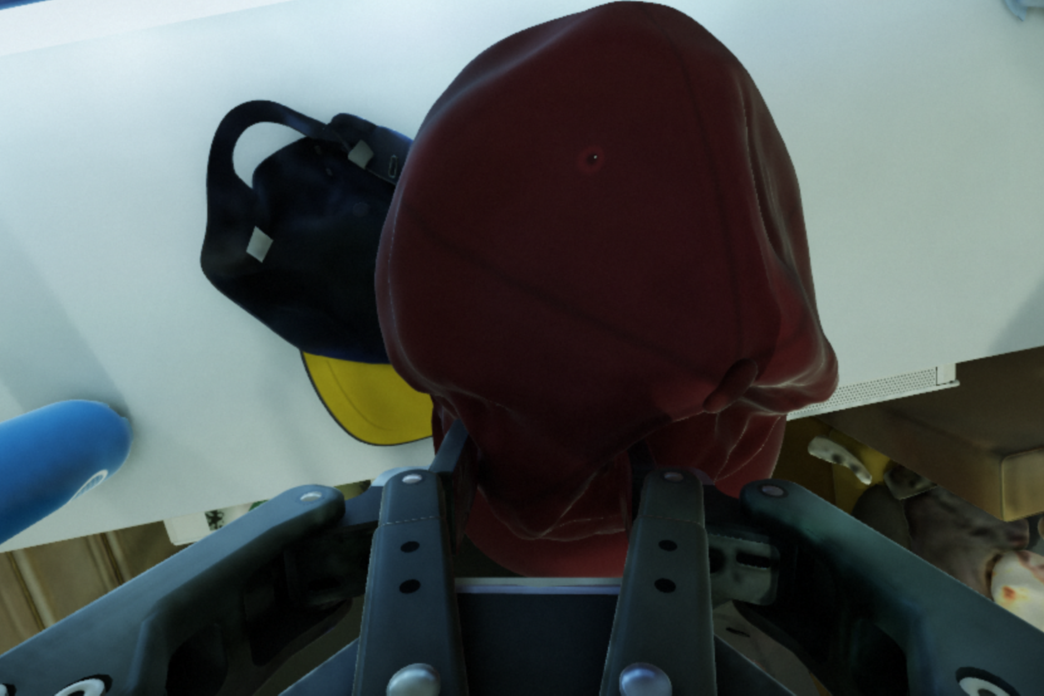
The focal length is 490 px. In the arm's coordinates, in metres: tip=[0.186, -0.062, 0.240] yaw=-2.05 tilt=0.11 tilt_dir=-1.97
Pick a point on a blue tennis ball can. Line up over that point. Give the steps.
Blue tennis ball can: at (16, 486)
Spot straight below the gripper: (515, 311)
Gap right in the image ≈ -0.320 m
Gap up in the image ≈ -0.091 m
Image right, in the arm's axes = (cos(yaw), sin(yaw)) = (cos(-2.05), sin(-2.05)) = (-0.461, -0.887)
Image up, in the arm's axes = (-sin(yaw), cos(yaw)) = (0.887, -0.461)
Move = gap right × image right + gap up × image up = -0.320 × (-0.461, -0.887) + (-0.091) × (0.887, -0.461) = (0.067, 0.326) m
Goal = tip + move = (0.186, -0.062) + (0.067, 0.326) = (0.253, 0.264) m
Length of the move = √(0.067² + 0.326²) = 0.333 m
Lined up before moving (within 0.02 m)? 0.333 ≥ 0.02, so no
